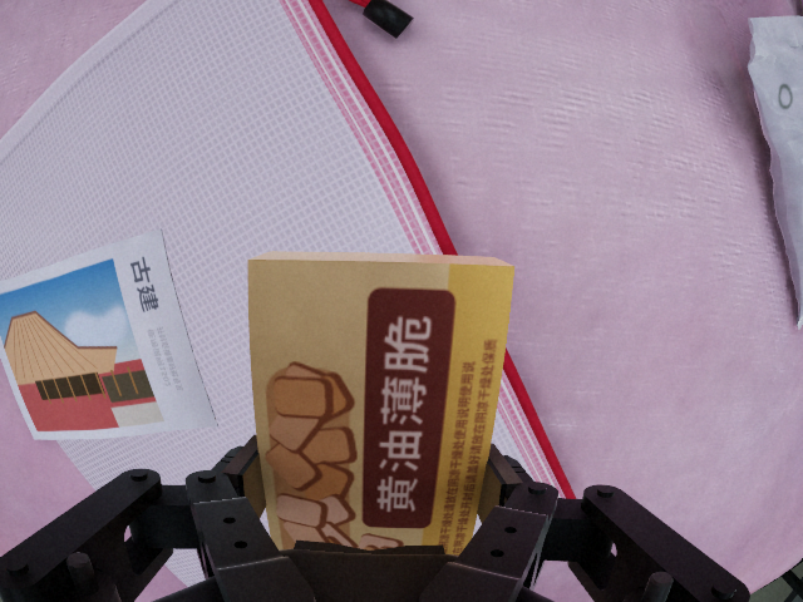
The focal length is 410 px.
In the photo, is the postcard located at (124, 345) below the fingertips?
no
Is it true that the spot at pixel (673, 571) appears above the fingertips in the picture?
no
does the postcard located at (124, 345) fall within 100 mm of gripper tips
no
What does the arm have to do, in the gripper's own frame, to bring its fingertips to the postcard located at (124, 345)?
115 mm left, 39 mm up, 22 mm forward
